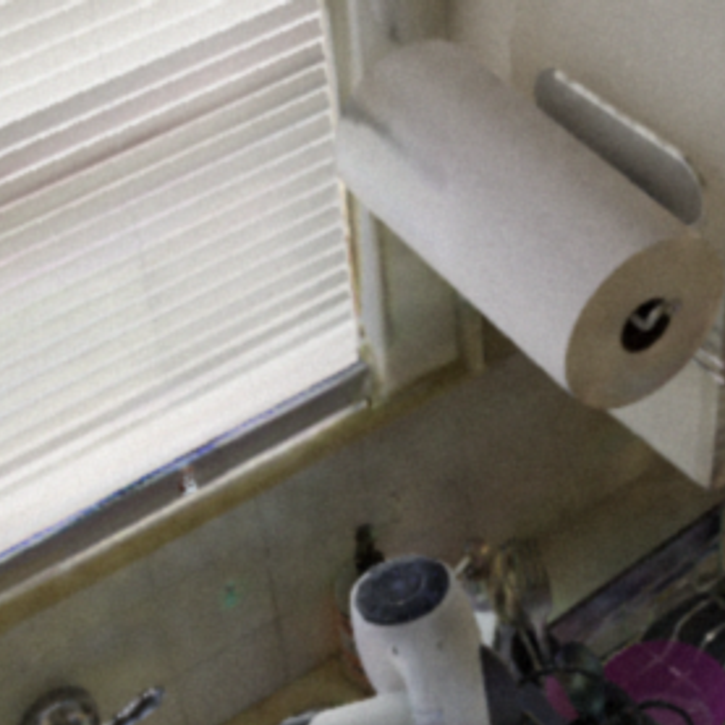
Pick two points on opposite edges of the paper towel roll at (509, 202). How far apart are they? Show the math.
Physical size: about 30.8 cm
Edge pixels: (366, 75), (687, 361)
Apparent size = sqrt((687 - 366)^2 + (361 - 75)^2) = 430 px
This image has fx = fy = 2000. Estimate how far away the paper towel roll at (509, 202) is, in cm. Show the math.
Distance = focal length * physical size / apparent size = 2000 * 30.8 / 430 = 143.3 cm
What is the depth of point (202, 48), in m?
1.411
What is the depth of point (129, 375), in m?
1.544
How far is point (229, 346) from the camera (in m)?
1.592
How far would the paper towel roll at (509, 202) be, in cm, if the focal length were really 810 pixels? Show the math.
Distance = focal length * physical size / apparent size = 810 * 30.8 / 430 = 58.0 cm
